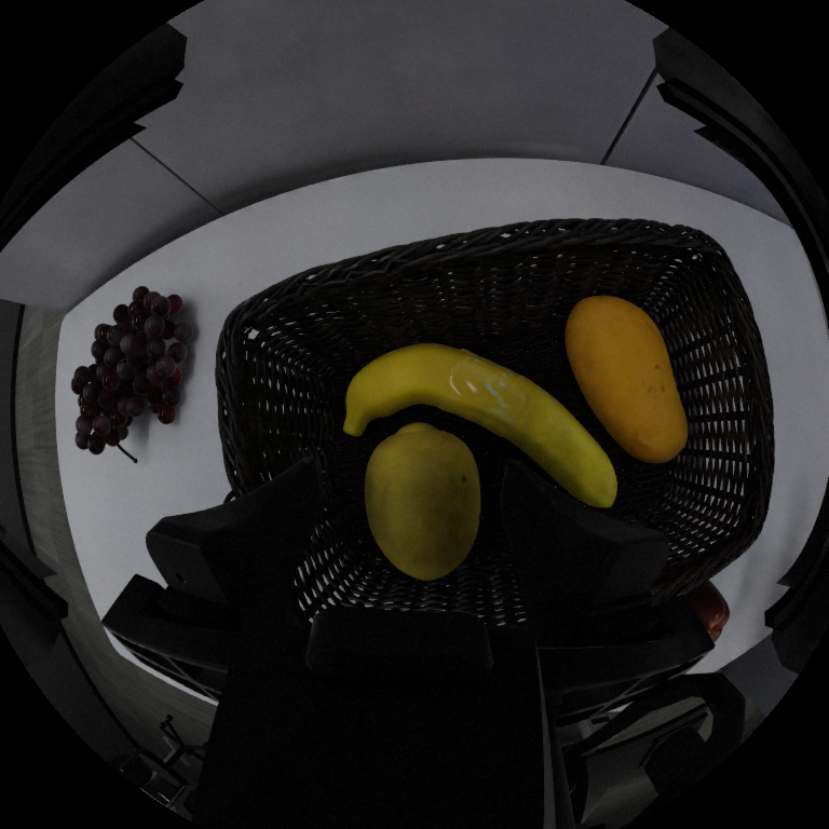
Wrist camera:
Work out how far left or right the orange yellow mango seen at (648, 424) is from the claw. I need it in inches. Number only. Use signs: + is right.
+5.3
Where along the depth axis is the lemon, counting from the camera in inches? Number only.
5.5
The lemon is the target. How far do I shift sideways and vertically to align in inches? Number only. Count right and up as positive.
[+0.2, -0.5]
